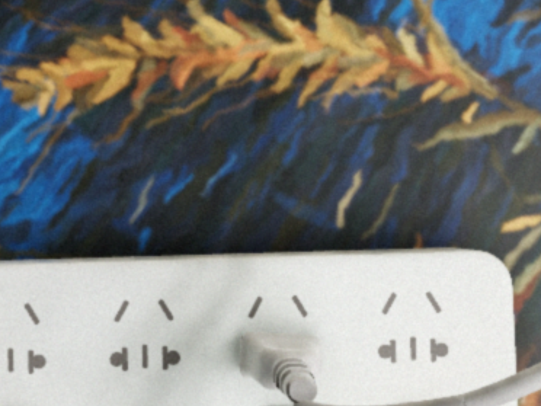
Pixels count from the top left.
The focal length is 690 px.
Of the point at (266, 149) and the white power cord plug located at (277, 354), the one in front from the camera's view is the white power cord plug located at (277, 354).
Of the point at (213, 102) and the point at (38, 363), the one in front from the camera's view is the point at (38, 363).
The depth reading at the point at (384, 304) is nine inches.
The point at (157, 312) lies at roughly eight inches from the camera.
